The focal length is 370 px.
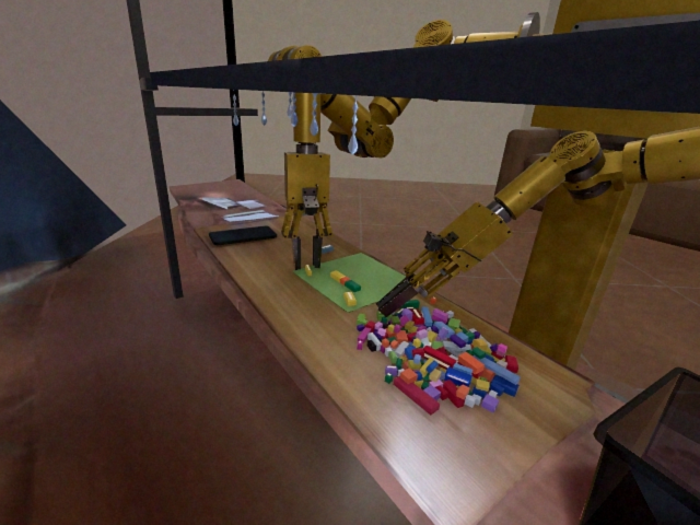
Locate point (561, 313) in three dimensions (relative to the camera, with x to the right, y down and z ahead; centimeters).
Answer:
(52.2, 12.5, 91.5)

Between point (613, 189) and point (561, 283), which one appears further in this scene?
point (561, 283)

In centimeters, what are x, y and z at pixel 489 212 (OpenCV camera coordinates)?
(21.5, -7.7, 57.1)

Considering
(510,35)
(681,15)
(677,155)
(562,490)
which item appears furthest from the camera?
(510,35)

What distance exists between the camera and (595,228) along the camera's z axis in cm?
81.6

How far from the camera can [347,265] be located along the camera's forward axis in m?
0.832

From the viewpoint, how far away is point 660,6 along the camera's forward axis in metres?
0.655

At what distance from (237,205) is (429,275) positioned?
819 mm

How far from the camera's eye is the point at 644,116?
2.318ft

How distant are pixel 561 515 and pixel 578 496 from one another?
3.5 cm

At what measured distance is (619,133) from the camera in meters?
0.742

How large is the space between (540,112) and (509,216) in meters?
0.423

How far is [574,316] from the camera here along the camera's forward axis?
2.931ft

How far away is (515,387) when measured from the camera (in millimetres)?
492

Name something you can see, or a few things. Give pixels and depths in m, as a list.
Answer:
- green rectangular sheet (365, 270): 0.812 m
- black slab (236, 235): 0.937 m

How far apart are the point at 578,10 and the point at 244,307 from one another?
0.877 meters

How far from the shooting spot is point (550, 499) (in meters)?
0.377

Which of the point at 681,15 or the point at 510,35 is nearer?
the point at 681,15
